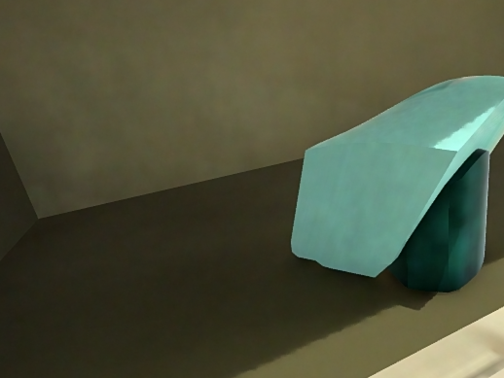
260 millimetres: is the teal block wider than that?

no

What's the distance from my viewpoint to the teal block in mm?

The distance from the camera to the teal block is 206 millimetres.

